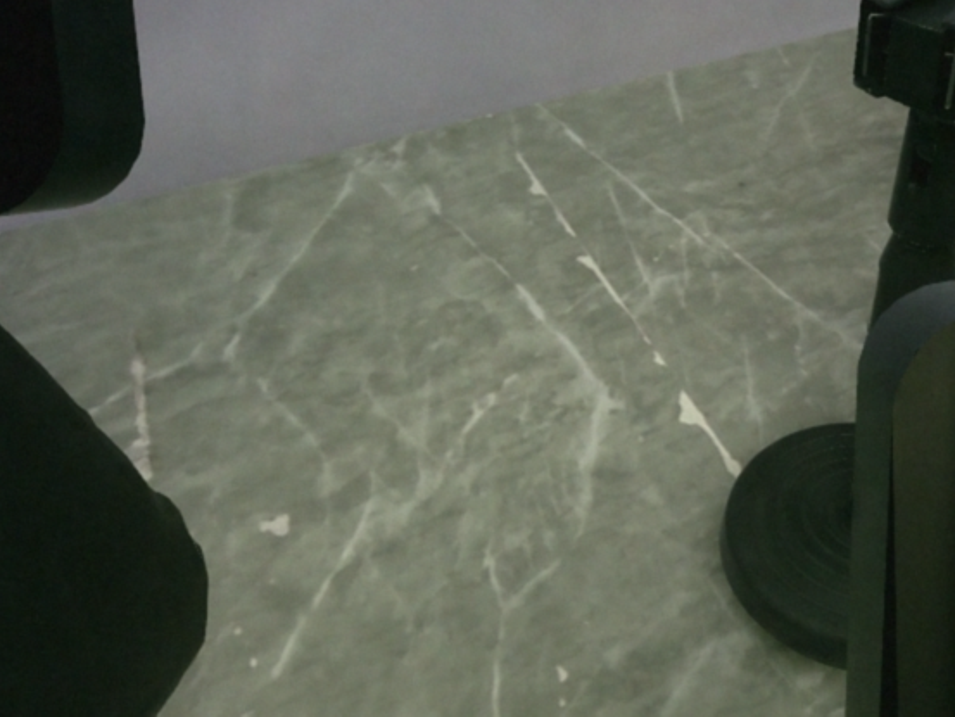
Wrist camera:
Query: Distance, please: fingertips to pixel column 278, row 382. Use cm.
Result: About 41.4 centimeters
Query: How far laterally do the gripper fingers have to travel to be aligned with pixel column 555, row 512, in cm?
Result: Left 3.0 centimeters
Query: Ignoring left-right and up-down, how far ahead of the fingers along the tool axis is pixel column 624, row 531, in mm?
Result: About 297 millimeters
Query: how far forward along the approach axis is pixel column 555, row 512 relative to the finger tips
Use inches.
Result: About 12.0 inches
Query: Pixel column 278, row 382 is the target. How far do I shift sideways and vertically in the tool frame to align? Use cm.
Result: Left 16.2 centimeters; down 7.3 centimeters
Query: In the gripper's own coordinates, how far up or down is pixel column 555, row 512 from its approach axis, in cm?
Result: Down 11.1 centimeters
